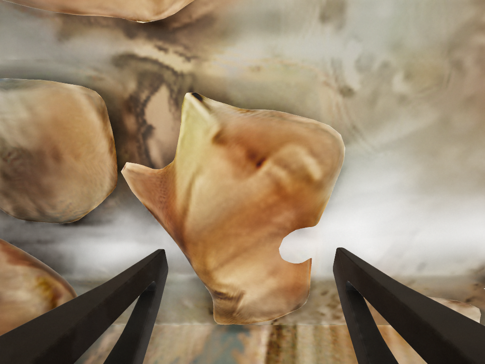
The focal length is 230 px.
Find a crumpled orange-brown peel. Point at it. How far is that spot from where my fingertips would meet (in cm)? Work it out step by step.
Where the fingertips would meet: pixel (248, 258), depth ≈ 11.3 cm
Crumpled orange-brown peel: pixel (228, 200), depth ≈ 8.3 cm
Forward = object depth - fingertip depth = 8.3 - 11.3 = -3.0 cm
Right of the fingertips ≈ -0.8 cm
Down from the fingertips ≈ -3.1 cm
Distance = sqrt(forward^2 + right^2 + down^2) = sqrt((-3.0)^2 + (-0.8)^2 + (-3.1)^2) = 4.4 cm
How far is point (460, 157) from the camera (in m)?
0.105
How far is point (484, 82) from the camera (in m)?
0.095
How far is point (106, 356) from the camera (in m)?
0.130
